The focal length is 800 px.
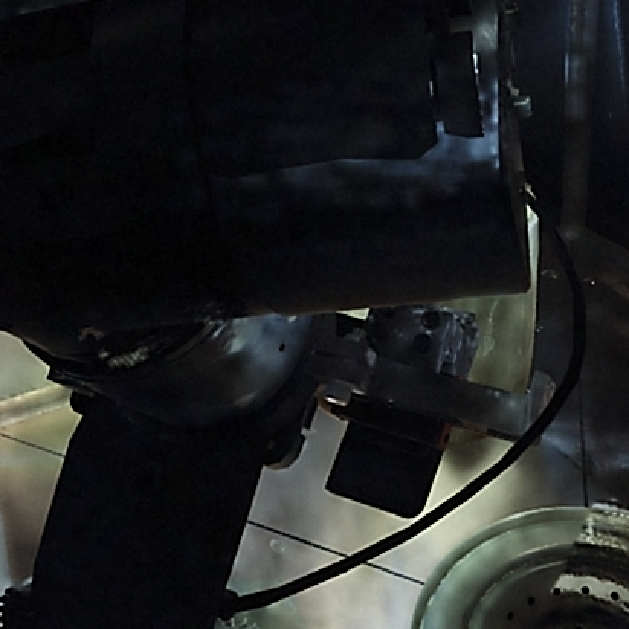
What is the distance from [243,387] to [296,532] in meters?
0.13

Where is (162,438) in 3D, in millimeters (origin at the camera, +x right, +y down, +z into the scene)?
(-38, 31, 206)

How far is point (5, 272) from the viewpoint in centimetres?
12.9

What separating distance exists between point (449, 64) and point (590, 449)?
0.827 feet

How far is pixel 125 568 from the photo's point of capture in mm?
200

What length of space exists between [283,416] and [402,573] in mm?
106

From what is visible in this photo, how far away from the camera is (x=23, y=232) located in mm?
124

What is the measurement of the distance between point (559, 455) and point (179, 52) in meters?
0.26

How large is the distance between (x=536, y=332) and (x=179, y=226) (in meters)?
0.31

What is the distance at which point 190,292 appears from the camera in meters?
0.12

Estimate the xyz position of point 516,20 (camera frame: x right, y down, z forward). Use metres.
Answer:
(0.029, -0.043, 0.115)

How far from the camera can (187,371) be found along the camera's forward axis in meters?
0.17

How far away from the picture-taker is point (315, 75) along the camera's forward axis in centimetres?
10.5

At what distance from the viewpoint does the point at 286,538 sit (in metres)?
0.30

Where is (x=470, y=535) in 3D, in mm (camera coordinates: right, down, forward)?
(57, 80, 288)

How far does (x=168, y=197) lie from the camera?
113 mm

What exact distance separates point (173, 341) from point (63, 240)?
0.153 ft

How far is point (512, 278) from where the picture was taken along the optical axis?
4.59 inches
